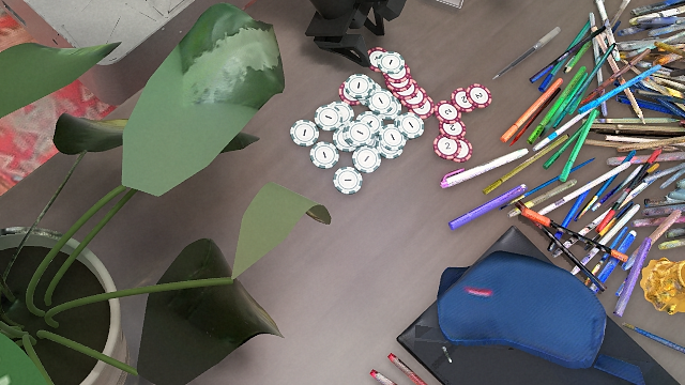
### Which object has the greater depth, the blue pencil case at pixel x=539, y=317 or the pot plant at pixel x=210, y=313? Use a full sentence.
Given the blue pencil case at pixel x=539, y=317 and the pot plant at pixel x=210, y=313, the farther one from the lens is the blue pencil case.

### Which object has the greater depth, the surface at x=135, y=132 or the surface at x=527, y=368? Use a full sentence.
Given the surface at x=135, y=132 and the surface at x=527, y=368, the farther one from the lens is the surface at x=527, y=368.

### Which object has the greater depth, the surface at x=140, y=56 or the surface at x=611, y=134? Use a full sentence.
Given the surface at x=140, y=56 and the surface at x=611, y=134, the farther one from the lens is the surface at x=140, y=56.

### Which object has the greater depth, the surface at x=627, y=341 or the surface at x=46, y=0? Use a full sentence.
Given the surface at x=627, y=341 and the surface at x=46, y=0, the farther one from the lens is the surface at x=46, y=0.

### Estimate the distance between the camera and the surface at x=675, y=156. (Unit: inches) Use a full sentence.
From the lens, the surface at x=675, y=156 is about 46.0 inches away.

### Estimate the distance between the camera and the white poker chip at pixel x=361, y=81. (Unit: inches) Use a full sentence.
The white poker chip at pixel x=361, y=81 is at a depth of 44.9 inches.

